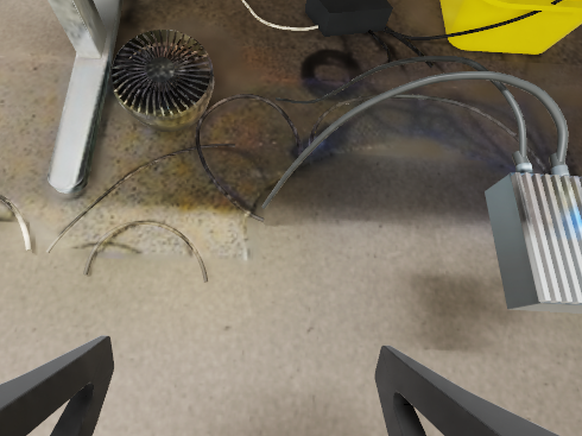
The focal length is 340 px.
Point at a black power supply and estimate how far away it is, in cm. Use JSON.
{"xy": [324, 5], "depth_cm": 79.8}
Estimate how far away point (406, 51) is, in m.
0.842
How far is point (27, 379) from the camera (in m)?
0.076
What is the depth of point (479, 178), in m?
0.732
